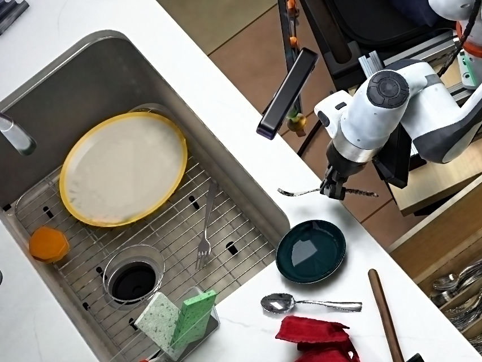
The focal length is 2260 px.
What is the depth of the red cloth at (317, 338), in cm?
381.8
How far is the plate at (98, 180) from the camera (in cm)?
453.7
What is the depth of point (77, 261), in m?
4.453
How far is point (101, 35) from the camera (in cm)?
444.2
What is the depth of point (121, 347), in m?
4.297
